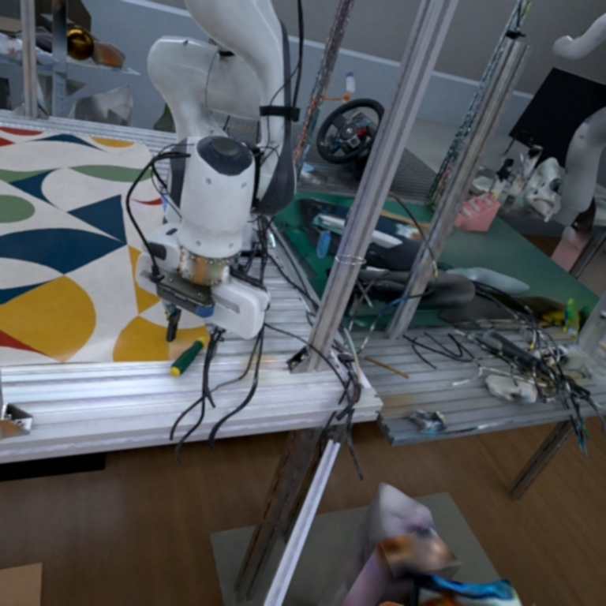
**Question:** How far off is the crumpled foil near column 423, row 419 from whoever took this picture?
**Answer:** 89.8 centimeters

**Question:** Tell me the distance between the camera and the steering wheel near column 358, row 135.
**Answer:** 176.4 centimeters

**Question:** Who's farther from the camera here, pixel column 59, row 426 or the screwdriver near column 181, row 360?
**Answer:** The screwdriver near column 181, row 360

**Question:** Which of these is closer to the viewer: pixel column 173, row 226 or pixel column 442, row 394?
**Answer:** Pixel column 173, row 226

**Question:** What is the depth value of pixel column 80, row 172?
**Answer:** 126.4 centimeters

**Question:** distance from camera to pixel column 471, row 393?
**Answer:** 102.6 centimeters

**Question:** Straight-line distance, pixel column 80, row 172 to the crumpled foil near column 423, row 419?
**Answer:** 98.4 centimeters

**Question:** Estimate, in the real 3D scene, the distance from pixel column 173, row 226 to the screwdriver near column 181, row 360.
**Answer:** 20.6 centimeters

